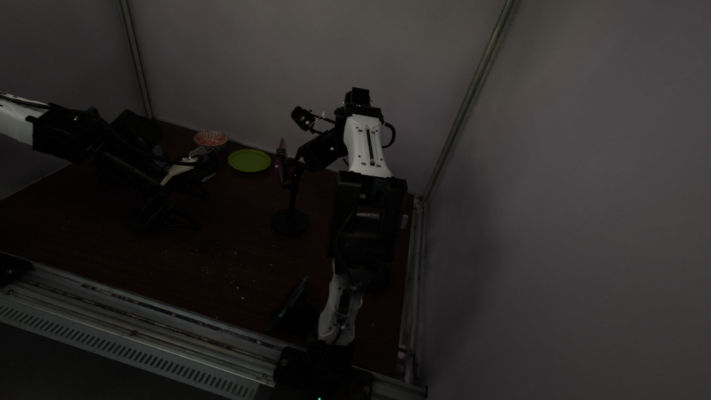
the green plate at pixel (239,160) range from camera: 1164 mm
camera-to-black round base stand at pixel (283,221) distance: 946 mm
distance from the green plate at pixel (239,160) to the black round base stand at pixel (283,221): 375 mm
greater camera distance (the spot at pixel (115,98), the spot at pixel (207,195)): The spot at pixel (115,98)
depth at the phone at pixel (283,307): 661 mm
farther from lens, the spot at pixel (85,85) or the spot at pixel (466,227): The spot at pixel (85,85)
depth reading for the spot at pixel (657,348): 226 mm
